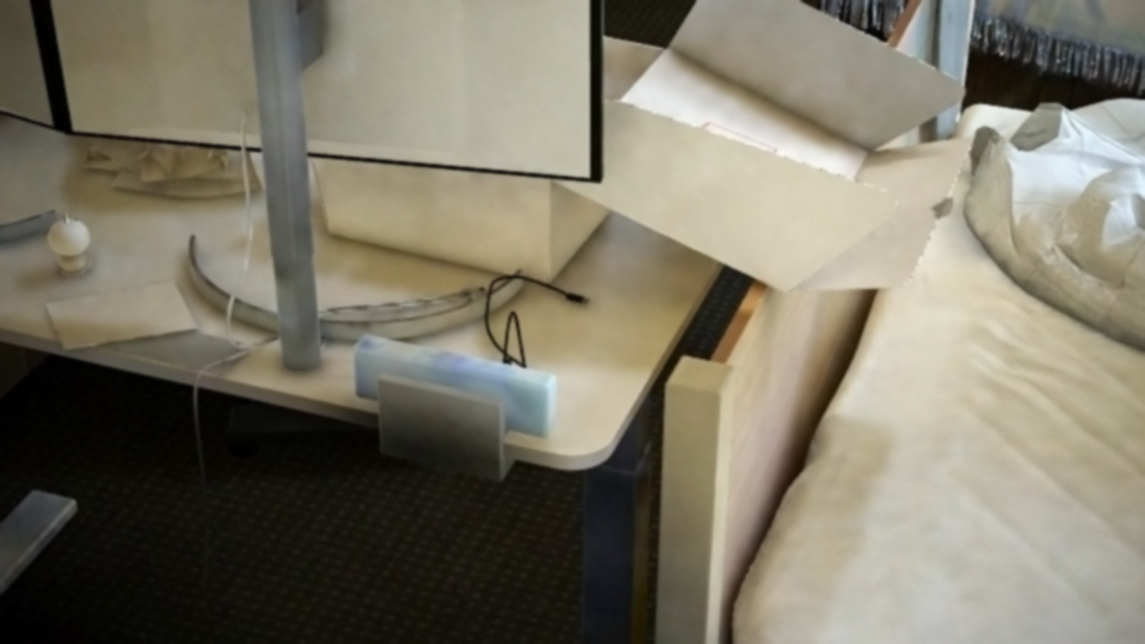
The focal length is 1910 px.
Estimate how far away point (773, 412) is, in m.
2.322
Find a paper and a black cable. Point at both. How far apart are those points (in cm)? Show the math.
Paper: at (115, 313), depth ≈ 217.5 cm
Black cable: at (577, 300), depth ≈ 220.9 cm
Difference across the image ≈ 52.7 cm
Depth difference = 220.9 − 217.5 = 3.4 cm
Total distance = √(difference across the image² + depth difference²) = √(52.7² + 3.4²) = 52.8 cm
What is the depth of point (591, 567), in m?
2.470
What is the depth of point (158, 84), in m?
2.049
